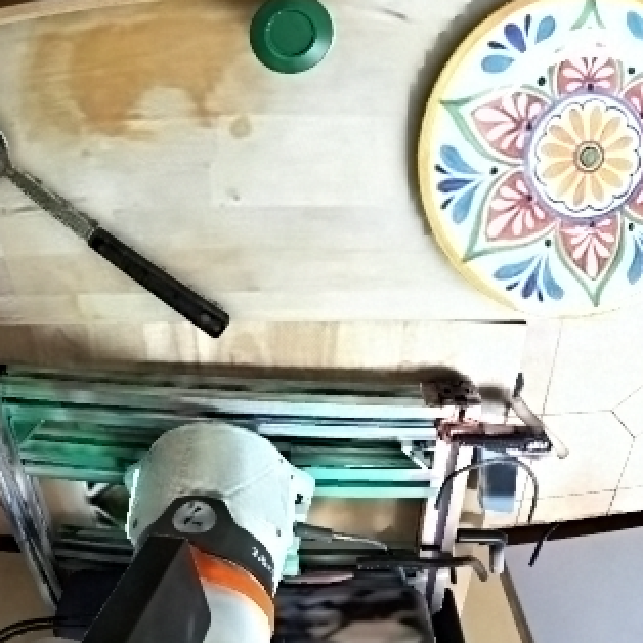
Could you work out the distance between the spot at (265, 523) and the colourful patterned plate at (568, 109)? The 3D distance between the spot at (265, 523) and the colourful patterned plate at (568, 109) comes to 15.7 inches.
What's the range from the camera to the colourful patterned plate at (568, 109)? The range from the camera to the colourful patterned plate at (568, 109) is 14.9 inches.
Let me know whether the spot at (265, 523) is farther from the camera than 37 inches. no
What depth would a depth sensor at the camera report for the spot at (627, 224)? Measured from the camera, the spot at (627, 224) is 16.5 inches away.
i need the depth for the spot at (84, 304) Measured from the camera, the spot at (84, 304) is 18.0 inches away.
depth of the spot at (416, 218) The z-distance from the camera to the spot at (416, 218) is 16.8 inches.
